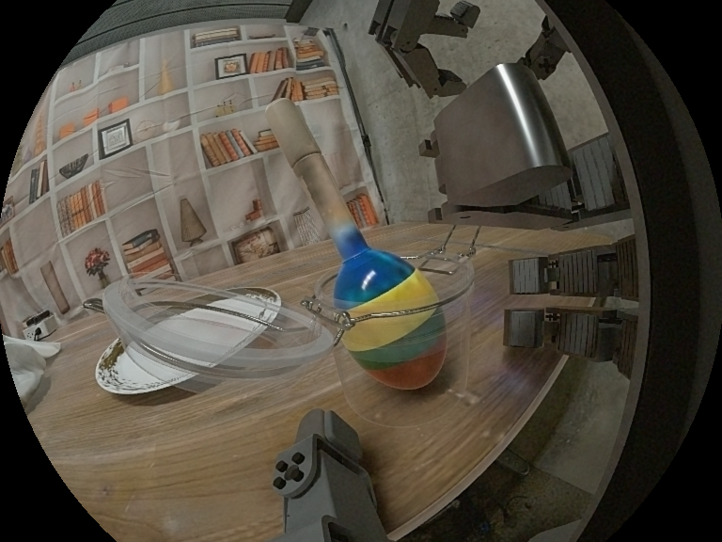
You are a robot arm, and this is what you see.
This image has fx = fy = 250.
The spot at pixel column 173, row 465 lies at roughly 86 mm from the camera.
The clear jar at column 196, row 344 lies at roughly 41 mm from the camera.
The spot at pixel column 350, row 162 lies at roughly 848 mm from the camera.
